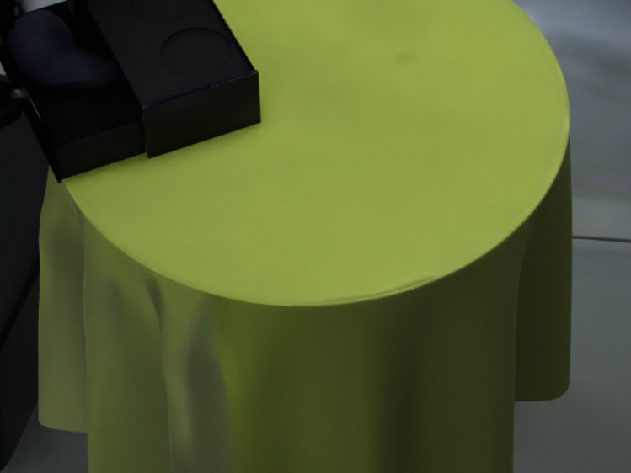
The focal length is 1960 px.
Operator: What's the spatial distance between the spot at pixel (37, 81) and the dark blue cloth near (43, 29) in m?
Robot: 0.06 meters
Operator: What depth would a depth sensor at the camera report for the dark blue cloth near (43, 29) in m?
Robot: 2.31 meters
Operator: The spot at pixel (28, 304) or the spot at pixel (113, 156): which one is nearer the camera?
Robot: The spot at pixel (113, 156)
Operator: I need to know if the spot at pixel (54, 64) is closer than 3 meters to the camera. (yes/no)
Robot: Yes
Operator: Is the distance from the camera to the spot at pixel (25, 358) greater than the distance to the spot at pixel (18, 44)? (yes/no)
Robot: Yes
